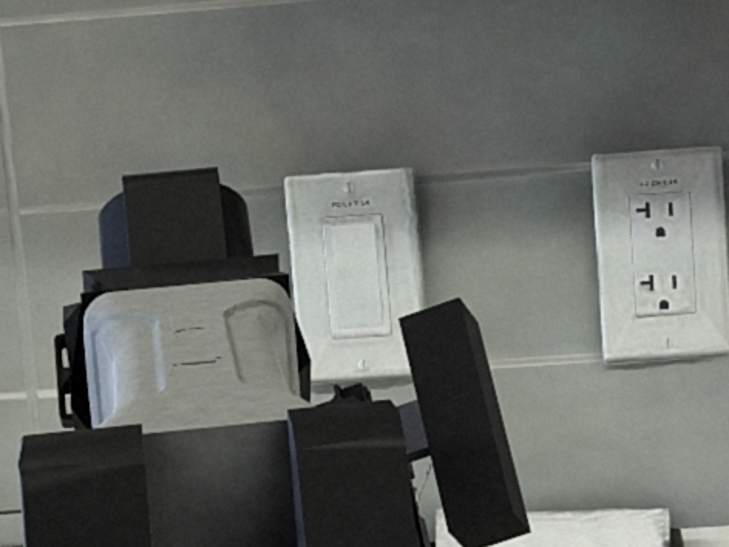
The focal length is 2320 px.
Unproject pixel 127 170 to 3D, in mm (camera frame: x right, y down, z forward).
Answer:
(-130, -56, 1270)

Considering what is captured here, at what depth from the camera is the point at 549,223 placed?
125.9 centimetres

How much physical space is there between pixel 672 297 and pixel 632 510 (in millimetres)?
117

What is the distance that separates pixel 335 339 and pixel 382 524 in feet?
2.412

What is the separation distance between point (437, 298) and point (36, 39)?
0.261m

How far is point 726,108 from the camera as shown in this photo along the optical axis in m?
1.242

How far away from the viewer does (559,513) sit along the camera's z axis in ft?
4.105

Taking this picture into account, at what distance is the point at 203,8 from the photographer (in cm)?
125.2

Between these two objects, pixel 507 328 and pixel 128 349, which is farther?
pixel 507 328

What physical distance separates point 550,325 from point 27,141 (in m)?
0.304

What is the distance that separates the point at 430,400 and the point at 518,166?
0.406 meters

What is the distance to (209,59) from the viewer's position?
4.122 feet

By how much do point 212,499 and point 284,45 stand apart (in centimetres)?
71.3

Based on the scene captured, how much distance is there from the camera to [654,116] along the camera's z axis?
4.087 feet

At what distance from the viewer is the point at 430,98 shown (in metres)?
1.252

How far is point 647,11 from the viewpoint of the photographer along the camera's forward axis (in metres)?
1.237

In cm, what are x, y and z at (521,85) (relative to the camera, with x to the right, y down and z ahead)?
(8.5, -10.1, 124.8)

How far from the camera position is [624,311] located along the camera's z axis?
125.7 centimetres

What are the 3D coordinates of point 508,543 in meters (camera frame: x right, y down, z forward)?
(0.078, 0.145, 1.245)
